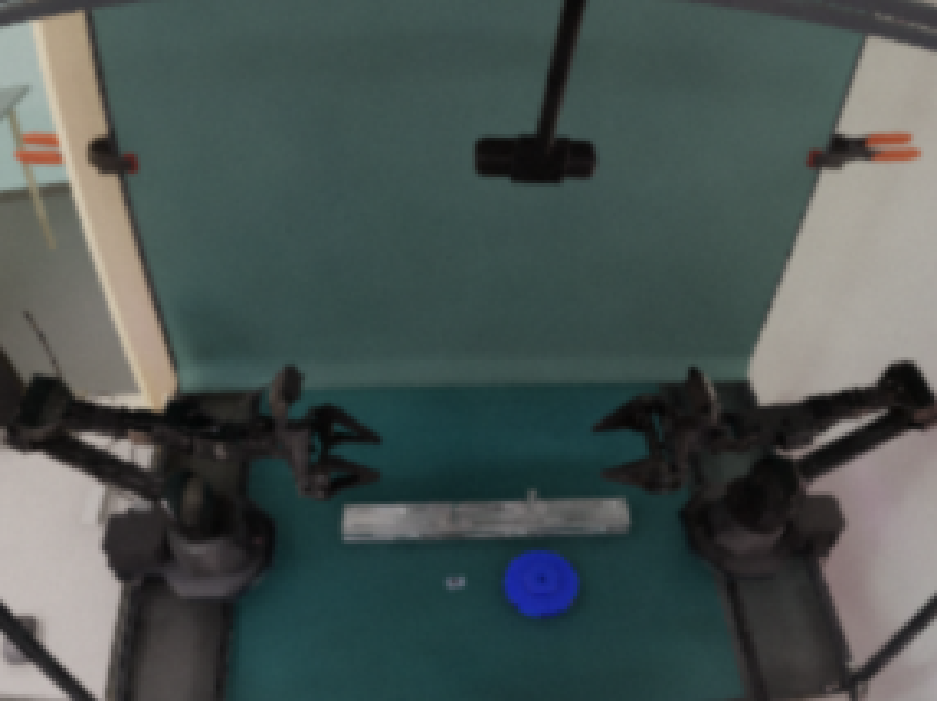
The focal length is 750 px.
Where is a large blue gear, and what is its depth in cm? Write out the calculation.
Pixel: (542, 574)
Edge pixels: (504, 583), (575, 583)
Span in pixels = 575 - 504 = 71 px
Physical span ≈ 11.9 cm
Depth = focal length · physical span / span in pixels = 750 · 11.9 / 71 = 125.7 cm
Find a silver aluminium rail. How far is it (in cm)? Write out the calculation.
Pixel: (427, 525)
Edge pixels: (344, 520), (628, 509)
Span in pixels = √((628 - 344)² + (520 - 509)²) = 284 px
Physical span ≈ 49.8 cm
Depth = focal length · physical span / span in pixels = 750 · 49.8 / 284 = 131.5 cm
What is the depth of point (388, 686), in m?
1.09
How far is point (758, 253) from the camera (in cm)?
137.1
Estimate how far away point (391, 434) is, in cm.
142.0
